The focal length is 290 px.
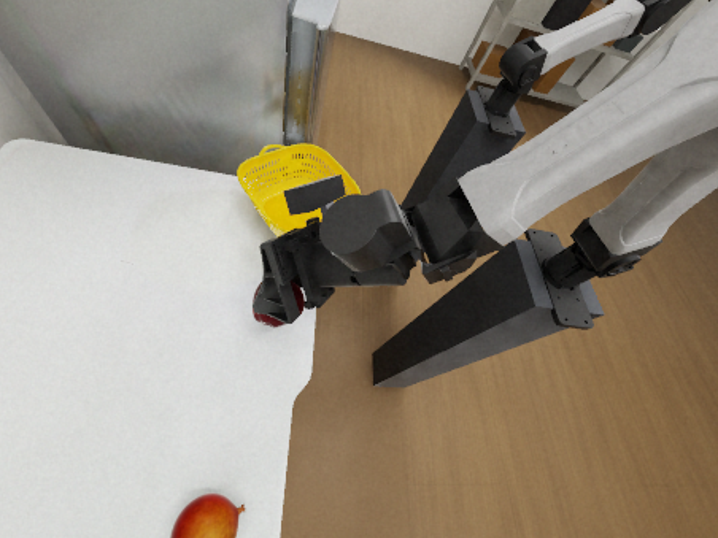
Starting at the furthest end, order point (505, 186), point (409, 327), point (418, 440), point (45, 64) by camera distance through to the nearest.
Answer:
point (418, 440), point (409, 327), point (45, 64), point (505, 186)

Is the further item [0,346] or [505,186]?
[0,346]

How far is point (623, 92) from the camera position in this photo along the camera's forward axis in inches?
8.62

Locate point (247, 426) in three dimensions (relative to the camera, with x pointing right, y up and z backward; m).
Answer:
(-0.162, -0.227, -0.399)

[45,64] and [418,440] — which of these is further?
[418,440]

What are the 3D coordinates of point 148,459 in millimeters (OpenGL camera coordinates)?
(-274, -248, -350)

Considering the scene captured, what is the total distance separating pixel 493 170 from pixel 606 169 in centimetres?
7.7

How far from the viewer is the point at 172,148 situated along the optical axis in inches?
25.48

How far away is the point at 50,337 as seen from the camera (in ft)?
1.26

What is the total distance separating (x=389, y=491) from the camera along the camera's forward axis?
106.1 cm

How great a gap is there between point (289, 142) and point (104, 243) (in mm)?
401

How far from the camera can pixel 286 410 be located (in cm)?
42.4

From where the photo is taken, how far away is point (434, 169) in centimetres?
96.3

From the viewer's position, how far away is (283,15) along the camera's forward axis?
449mm

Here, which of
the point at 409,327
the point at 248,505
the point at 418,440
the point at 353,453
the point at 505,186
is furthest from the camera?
the point at 418,440

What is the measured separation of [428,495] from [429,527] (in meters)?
0.09

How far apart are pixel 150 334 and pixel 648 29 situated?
115.3cm

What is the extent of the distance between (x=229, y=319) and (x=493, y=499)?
4.253ft

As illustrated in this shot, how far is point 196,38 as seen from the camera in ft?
1.54

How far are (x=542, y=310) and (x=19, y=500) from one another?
763 millimetres

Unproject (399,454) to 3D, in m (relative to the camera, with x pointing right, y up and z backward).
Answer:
(0.153, -0.736, -1.132)

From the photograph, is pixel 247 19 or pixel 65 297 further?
pixel 247 19

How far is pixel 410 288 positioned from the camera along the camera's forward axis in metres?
1.55
